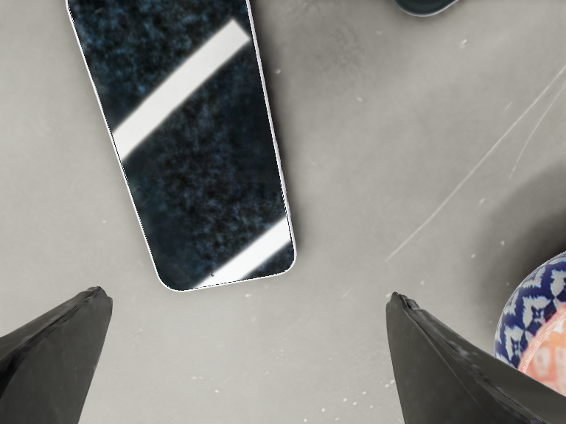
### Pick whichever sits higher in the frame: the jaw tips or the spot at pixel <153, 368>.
In the frame, the jaw tips appear higher than the spot at pixel <153, 368>.

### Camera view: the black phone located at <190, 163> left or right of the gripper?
Left, no doubt.

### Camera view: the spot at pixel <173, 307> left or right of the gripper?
Left, no doubt.

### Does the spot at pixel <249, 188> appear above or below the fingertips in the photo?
In the photo, the spot at pixel <249, 188> is above the fingertips.

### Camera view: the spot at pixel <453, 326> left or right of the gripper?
Right, no doubt.

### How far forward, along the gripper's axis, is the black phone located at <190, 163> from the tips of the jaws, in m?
0.075 m forward.

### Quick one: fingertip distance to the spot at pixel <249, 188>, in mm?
I'd put it at 77 mm.

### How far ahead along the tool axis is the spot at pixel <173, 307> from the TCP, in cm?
About 4.8 cm, forward only.

